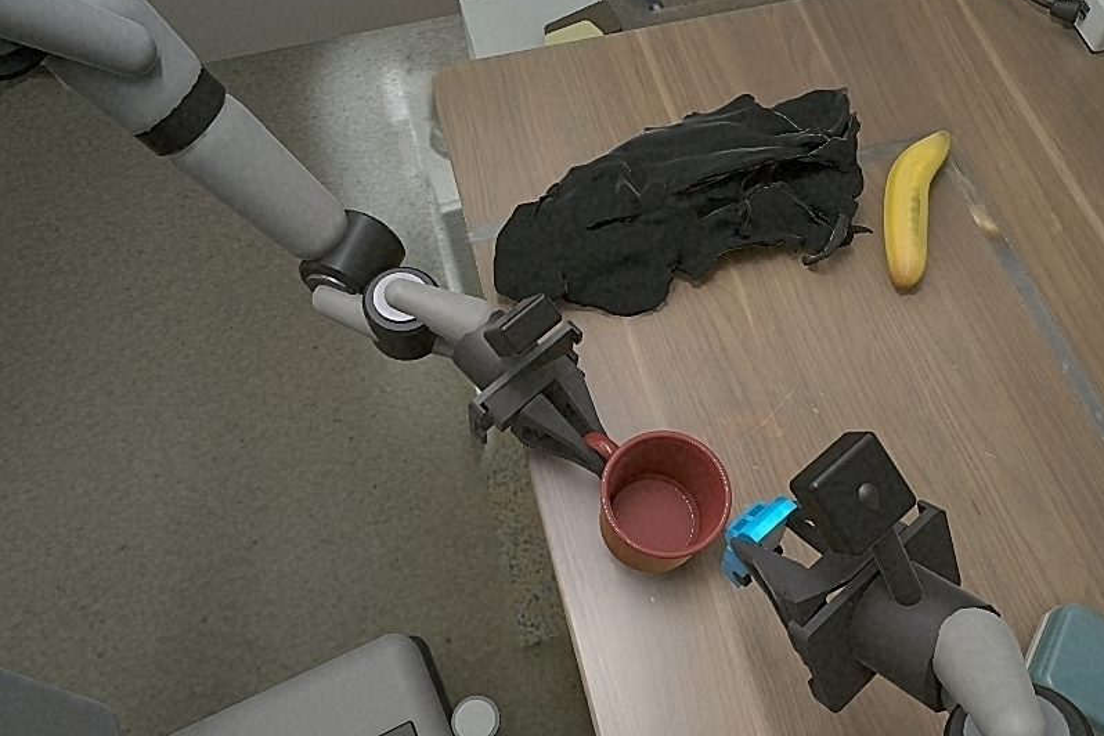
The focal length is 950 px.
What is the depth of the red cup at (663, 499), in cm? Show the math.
Real size: about 9.9 cm
Edges: (652, 431), (675, 566)
Size in the image = sqrt((675 - 652)^2 + (566 - 431)^2) = 137 px
Distance = focal length * real size / size in the image = 950 * 9.9 / 137 = 68.6 cm
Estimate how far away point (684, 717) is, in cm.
67.4
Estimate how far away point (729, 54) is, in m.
0.97
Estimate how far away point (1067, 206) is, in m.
0.89
